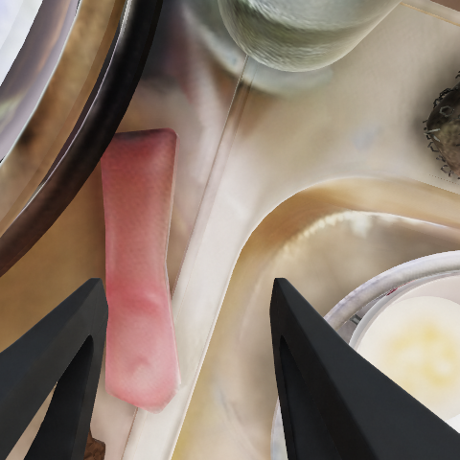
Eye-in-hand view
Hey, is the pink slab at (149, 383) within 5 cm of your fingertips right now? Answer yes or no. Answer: No.
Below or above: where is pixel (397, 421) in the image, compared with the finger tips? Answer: Below.
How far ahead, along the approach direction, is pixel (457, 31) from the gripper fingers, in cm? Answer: Approx. 12.0 cm.
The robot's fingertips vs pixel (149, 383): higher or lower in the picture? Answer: Higher.
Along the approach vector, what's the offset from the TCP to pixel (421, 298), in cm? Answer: Approx. 12.9 cm.
